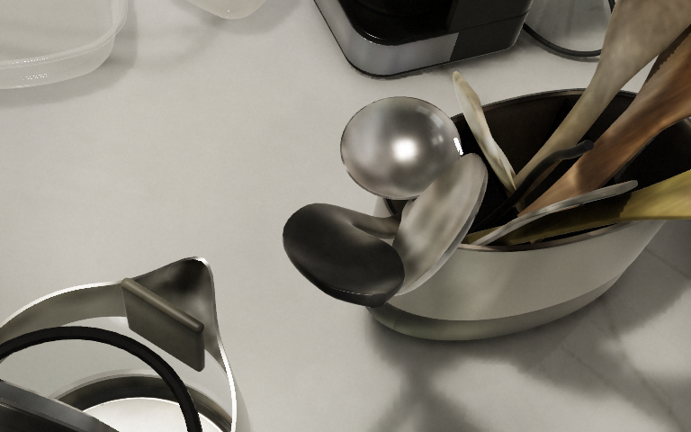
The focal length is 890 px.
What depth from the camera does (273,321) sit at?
0.62m

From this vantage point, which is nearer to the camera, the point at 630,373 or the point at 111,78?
the point at 630,373

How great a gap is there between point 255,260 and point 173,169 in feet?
0.32

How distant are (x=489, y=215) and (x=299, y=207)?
172mm

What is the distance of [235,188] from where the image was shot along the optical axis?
670 mm

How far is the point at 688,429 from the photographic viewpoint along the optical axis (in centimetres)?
61.5

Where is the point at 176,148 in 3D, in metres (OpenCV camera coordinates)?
(-0.130, -0.052, 0.682)

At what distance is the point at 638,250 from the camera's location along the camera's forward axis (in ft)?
1.98

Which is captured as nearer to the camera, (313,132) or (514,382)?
(514,382)

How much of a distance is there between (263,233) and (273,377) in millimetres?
112

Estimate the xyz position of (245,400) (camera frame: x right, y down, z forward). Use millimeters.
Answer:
(-66, 122, 586)

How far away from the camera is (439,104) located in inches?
29.04

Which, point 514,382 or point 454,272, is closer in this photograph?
point 454,272

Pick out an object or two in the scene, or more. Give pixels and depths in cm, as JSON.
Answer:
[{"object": "cream utensil", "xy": [486, 141], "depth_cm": 49.8}, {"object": "black spoon", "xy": [318, 252], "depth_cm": 34.7}, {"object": "grey utensil", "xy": [625, 188], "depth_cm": 46.1}, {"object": "small steel ladle", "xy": [408, 134], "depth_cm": 48.8}, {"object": "large steel spoon", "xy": [435, 233], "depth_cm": 40.6}, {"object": "black utensil", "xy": [539, 169], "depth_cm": 49.3}]

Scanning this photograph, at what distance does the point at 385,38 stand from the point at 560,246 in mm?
258

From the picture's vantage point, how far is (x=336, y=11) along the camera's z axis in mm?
733

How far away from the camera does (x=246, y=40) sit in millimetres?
747

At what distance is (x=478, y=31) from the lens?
0.73 meters
